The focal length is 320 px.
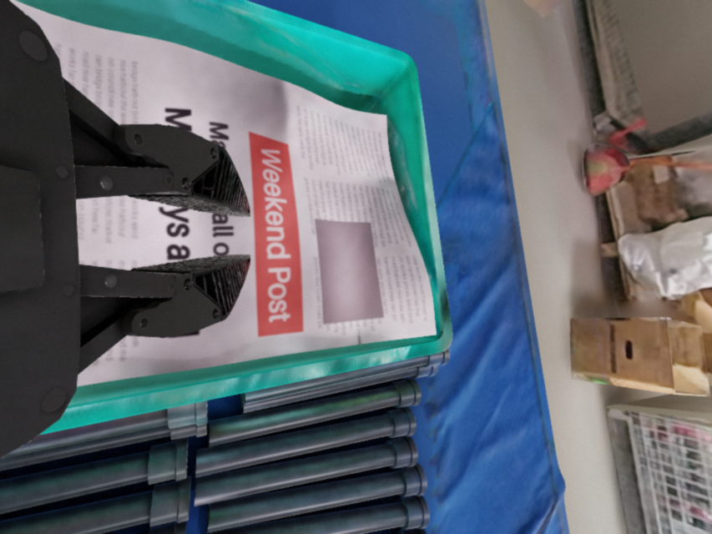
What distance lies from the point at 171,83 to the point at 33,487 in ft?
1.083

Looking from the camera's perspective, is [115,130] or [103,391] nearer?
[115,130]

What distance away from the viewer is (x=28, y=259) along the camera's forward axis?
58 mm

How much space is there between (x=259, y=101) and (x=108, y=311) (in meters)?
0.229

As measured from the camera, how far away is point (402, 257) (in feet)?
0.981

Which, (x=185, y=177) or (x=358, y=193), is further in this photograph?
(x=358, y=193)

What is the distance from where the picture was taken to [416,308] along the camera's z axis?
0.289 metres

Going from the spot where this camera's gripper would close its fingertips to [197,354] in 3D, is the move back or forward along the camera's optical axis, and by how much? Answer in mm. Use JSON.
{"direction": "forward", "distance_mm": 21}

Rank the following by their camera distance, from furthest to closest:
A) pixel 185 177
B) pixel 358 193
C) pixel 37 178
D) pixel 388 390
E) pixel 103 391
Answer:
pixel 388 390, pixel 358 193, pixel 103 391, pixel 185 177, pixel 37 178

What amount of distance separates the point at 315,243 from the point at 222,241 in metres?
0.071

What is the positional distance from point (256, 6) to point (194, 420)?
14.00 inches

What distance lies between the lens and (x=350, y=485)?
1.215 ft

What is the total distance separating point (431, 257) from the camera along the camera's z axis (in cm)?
31.0

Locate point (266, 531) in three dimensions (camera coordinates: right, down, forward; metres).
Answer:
(-0.089, 0.267, 0.327)

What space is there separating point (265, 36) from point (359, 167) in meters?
0.137

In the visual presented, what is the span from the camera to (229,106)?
0.830 ft

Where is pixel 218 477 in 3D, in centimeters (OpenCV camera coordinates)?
(-13.5, 20.7, 31.9)

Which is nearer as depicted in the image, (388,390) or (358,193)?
(358,193)

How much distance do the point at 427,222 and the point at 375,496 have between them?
1.056 ft

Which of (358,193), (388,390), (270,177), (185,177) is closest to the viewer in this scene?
(185,177)

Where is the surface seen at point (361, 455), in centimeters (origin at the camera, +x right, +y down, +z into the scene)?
(0.7, 22.2, 37.9)

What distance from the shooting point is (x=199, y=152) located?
131mm

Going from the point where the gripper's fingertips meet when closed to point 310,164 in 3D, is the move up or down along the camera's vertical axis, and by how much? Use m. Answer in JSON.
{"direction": "up", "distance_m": 0.072}

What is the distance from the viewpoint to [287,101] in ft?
0.953

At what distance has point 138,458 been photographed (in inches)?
11.46

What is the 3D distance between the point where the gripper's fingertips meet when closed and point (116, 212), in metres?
0.090

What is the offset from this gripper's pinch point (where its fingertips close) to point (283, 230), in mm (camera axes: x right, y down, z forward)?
(12, -9, 56)
